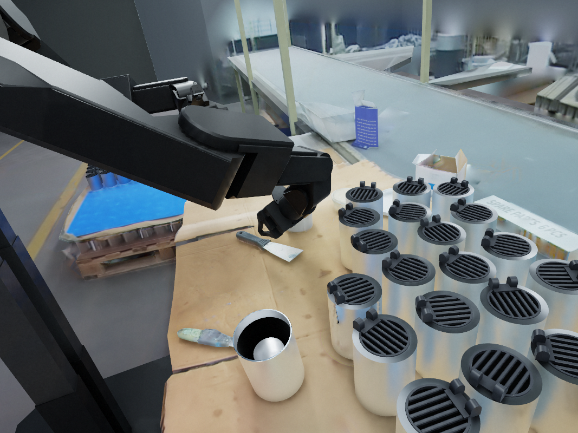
Which of the surface at 499,238 and the silver cylinder at 382,343 is at the front, depth-wise?
A) the silver cylinder at 382,343
B) the surface at 499,238
Answer:
A
Estimate depth: the putty knife at 286,251.
A) 2.167 metres
B) 1.372 metres
C) 0.869 metres
Answer:
C
Work out how much farther the surface at 144,199 lies from the camera than the surface at 544,175 does.
A) 2.823 metres
B) 1.295 metres
C) 6.155 metres
D) 0.594 metres
Answer:
B
Looking at this photo, would you say the surface at 118,377 is nearer to the camera than the surface at 123,207?
A) Yes
B) No
Answer:
A
Is the surface at 442,421 or is the surface at 72,379 the farther one from the camera?
A) the surface at 72,379
B) the surface at 442,421
Answer:
A
Give me the direct distance from the silver cylinder at 382,343 to the surface at 499,238.
A) 0.112 metres
B) 0.314 metres
C) 0.067 metres
D) 0.188 metres
Answer:
B
How far are the surface at 72,379 and the putty knife at 286,251 from each other?
A) 1.029 metres
B) 0.284 metres
C) 0.541 metres
D) 0.149 metres
Answer:
C
